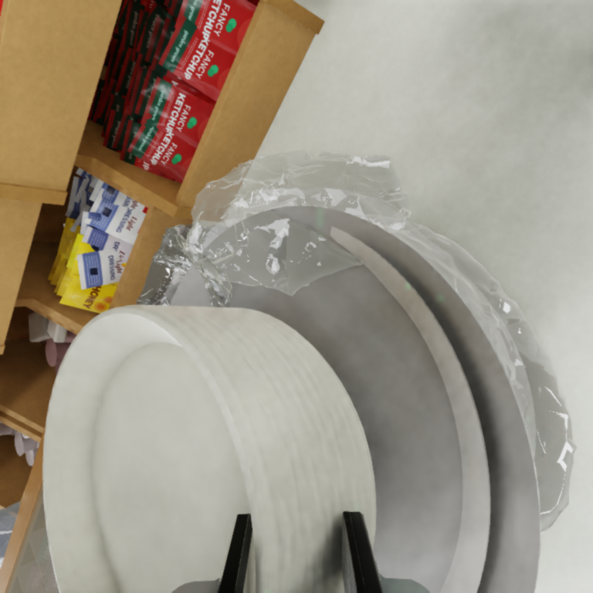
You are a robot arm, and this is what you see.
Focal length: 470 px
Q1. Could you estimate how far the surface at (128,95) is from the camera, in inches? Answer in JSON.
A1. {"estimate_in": 13.6}

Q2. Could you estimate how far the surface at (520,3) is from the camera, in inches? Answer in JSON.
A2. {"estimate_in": 9.0}

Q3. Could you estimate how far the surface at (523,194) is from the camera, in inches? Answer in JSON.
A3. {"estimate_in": 9.1}

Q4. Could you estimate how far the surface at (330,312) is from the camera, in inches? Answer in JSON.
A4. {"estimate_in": 9.5}

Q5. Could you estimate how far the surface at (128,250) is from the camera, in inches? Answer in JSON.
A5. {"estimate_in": 16.0}

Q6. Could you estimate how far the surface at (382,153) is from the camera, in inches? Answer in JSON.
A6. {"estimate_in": 11.2}

